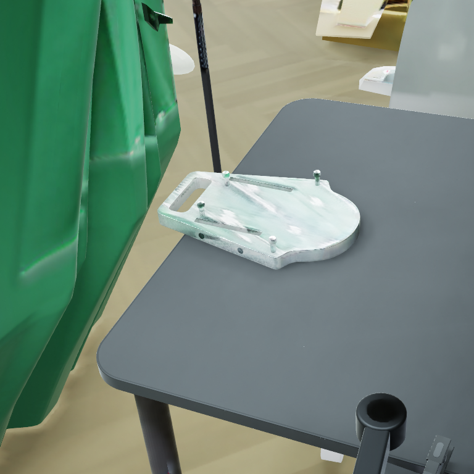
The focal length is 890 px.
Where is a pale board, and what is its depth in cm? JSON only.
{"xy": [290, 214], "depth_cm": 122.6}
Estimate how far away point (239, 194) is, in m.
1.276
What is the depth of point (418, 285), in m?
1.116
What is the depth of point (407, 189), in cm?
128.4
